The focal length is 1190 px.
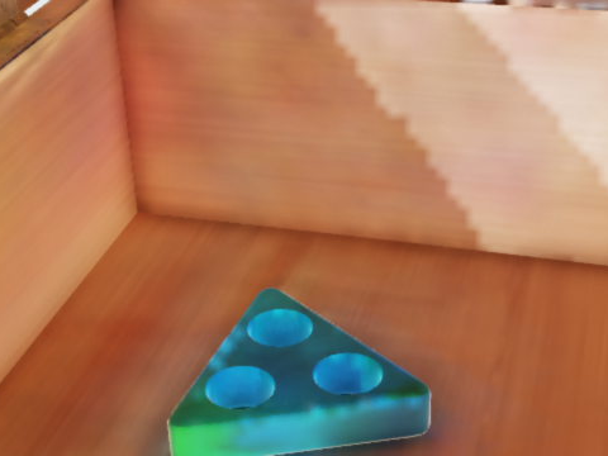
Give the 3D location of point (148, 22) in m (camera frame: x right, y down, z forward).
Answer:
(-0.035, -0.046, 0.266)

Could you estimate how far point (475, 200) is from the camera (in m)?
0.266

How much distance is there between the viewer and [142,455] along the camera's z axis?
0.704 ft

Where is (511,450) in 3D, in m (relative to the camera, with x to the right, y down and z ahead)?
(0.037, 0.040, 0.213)

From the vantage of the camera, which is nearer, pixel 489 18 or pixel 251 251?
pixel 489 18

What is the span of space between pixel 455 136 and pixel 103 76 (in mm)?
80

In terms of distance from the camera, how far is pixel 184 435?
0.207 meters

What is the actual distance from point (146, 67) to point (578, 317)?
111 millimetres

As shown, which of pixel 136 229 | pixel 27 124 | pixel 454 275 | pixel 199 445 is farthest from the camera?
pixel 136 229

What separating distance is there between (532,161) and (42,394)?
4.49 inches

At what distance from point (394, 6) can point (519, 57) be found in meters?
0.028

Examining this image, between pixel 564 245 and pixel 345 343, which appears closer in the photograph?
pixel 345 343

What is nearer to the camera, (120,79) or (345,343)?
(345,343)

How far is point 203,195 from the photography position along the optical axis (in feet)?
0.937

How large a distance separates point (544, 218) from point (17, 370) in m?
0.118

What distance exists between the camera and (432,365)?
235mm

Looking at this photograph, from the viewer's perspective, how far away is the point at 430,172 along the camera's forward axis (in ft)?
0.872

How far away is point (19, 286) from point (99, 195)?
39 mm

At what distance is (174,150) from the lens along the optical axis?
0.281m

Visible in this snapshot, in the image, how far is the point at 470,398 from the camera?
226mm

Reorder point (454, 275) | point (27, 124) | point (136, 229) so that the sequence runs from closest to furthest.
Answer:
point (27, 124), point (454, 275), point (136, 229)

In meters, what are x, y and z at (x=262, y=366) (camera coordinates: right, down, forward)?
(-0.008, 0.026, 0.221)

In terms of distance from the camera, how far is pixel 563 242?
0.265m
